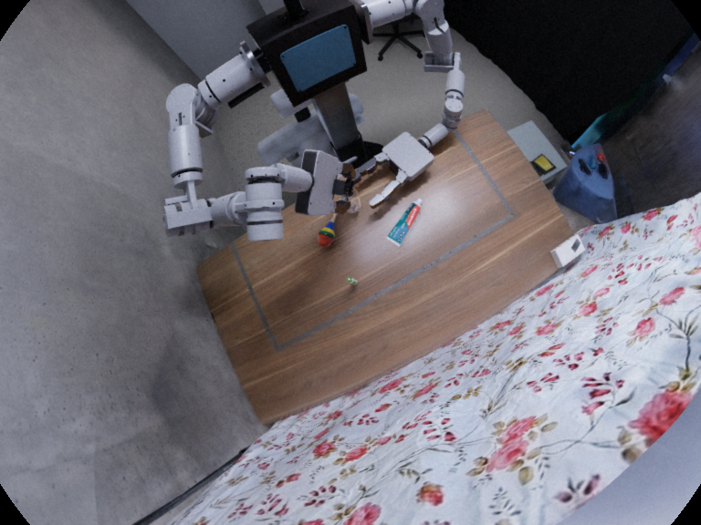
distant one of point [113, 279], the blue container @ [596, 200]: the blue container @ [596, 200]
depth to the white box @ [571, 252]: 85 centimetres
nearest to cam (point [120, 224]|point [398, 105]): point [120, 224]
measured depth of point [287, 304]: 105 centimetres
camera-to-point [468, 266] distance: 96 centimetres
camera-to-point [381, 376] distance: 96 centimetres
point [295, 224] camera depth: 110 centimetres
